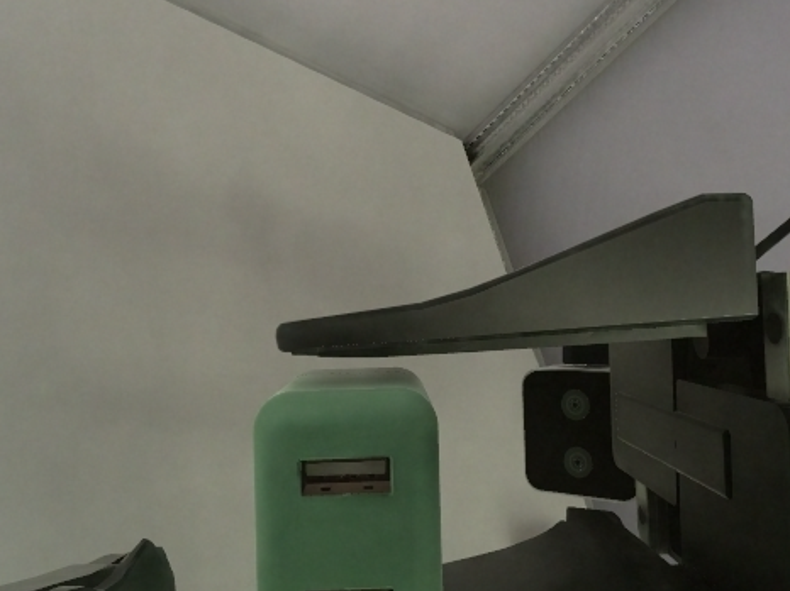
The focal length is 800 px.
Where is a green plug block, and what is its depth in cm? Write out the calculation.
Pixel: (328, 441)
Edges: (254, 501), (440, 496)
Size in pixels = √((440 - 254)² + (501 - 496)²) = 186 px
True size ≈ 2.6 cm
Distance from the camera = focal length × true size / size in pixels = 800 × 2.6 / 186 = 11.2 cm
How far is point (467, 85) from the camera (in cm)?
67.8
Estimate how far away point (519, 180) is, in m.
0.718
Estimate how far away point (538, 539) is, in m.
0.185
